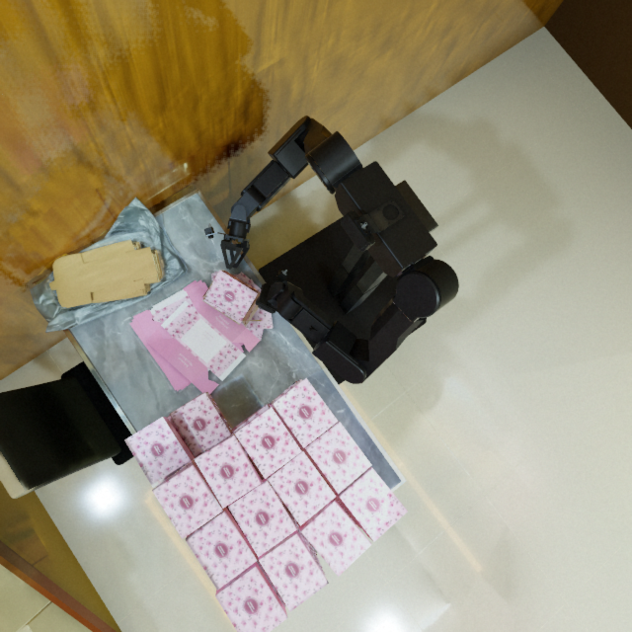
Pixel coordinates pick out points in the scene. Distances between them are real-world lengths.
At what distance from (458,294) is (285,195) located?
1000mm

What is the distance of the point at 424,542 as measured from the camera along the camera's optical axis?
2.465 meters

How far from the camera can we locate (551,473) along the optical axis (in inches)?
102.82

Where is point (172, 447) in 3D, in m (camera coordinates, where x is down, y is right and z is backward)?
(0.349, -0.380, -1.440)

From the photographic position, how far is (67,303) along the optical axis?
5.692ft

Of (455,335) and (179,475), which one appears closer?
(179,475)

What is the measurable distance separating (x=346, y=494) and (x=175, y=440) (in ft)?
1.546

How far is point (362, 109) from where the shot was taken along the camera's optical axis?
7.882 ft

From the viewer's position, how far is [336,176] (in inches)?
53.14

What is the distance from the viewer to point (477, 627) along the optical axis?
7.945ft

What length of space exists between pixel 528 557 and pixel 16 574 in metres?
2.114

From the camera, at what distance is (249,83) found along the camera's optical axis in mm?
1622

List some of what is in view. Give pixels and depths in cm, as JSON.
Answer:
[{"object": "pink floral flat cardboard", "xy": [200, 353], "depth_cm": 176.9}, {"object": "pink box", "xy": [269, 519], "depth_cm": 137.0}, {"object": "grey plastic bag", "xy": [138, 217], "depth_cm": 178.9}]

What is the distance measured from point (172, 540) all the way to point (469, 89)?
272.6 cm

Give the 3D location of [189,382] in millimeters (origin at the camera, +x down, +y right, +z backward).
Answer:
(214, -407, -1747)

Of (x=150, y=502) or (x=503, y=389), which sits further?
(x=503, y=389)

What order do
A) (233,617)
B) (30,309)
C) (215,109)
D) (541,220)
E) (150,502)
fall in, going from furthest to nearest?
(541,220) > (150,502) > (30,309) > (215,109) > (233,617)

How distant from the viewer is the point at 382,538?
96.21 inches
